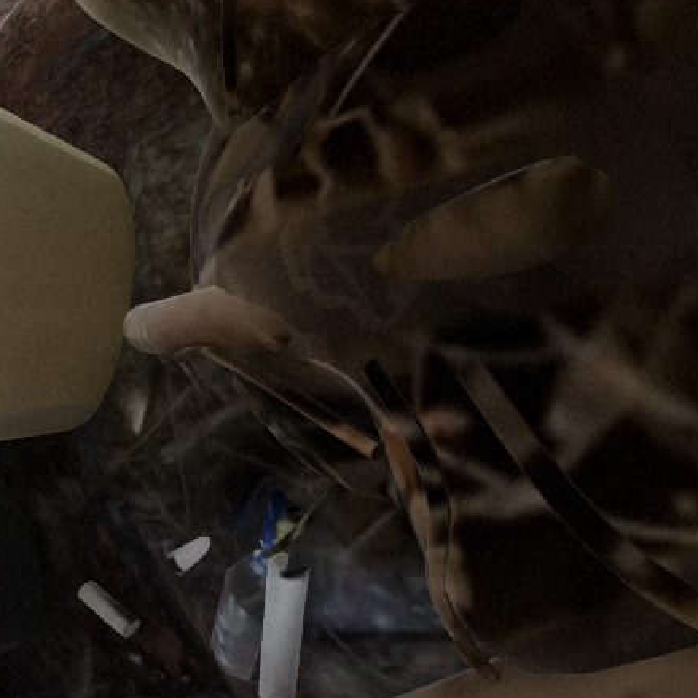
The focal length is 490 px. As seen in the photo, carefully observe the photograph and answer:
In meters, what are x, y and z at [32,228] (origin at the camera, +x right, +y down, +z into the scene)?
(-0.165, -0.057, 0.214)

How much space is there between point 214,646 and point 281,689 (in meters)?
0.06

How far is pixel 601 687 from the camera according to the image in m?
0.06

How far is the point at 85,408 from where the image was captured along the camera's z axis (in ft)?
0.98

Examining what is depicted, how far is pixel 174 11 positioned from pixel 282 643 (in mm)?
266

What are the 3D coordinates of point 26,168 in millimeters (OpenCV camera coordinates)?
(-176, -91, 213)

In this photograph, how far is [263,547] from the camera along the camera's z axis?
0.20m

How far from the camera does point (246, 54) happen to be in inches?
5.58

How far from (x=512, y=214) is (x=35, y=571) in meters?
0.43

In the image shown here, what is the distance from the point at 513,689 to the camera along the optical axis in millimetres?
67

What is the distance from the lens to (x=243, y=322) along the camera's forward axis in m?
0.13

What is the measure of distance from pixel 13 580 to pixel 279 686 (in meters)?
0.25

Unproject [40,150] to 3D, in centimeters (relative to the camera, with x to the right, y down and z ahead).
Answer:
(-18.2, -10.9, 23.1)

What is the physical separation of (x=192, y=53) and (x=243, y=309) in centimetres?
11.7

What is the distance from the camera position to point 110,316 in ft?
0.91

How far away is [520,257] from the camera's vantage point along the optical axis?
6.9 centimetres

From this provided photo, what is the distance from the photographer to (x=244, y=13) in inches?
5.12
